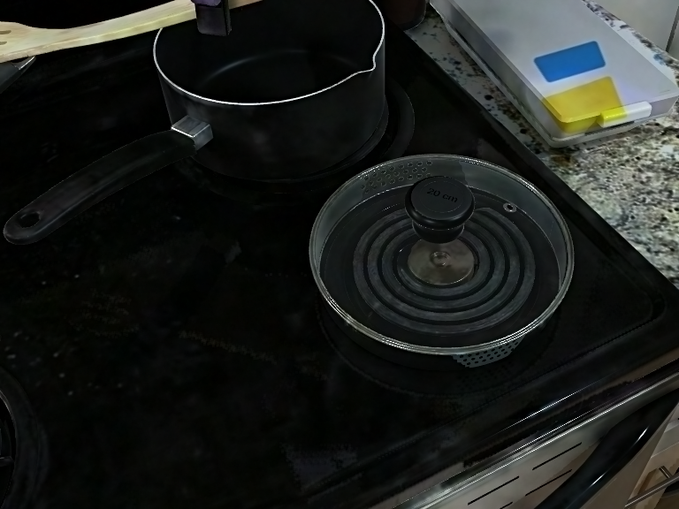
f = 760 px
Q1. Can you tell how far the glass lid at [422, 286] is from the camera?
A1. 21.8 inches

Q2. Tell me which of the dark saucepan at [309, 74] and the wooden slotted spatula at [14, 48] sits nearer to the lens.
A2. The wooden slotted spatula

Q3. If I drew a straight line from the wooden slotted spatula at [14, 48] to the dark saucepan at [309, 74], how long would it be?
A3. 12.0 inches

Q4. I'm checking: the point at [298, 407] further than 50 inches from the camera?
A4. Nope

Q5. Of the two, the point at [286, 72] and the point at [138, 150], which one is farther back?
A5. The point at [286, 72]

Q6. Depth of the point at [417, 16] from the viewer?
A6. 37.2 inches

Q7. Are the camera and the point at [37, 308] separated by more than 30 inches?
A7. Nope

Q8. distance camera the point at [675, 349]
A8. 22.0 inches

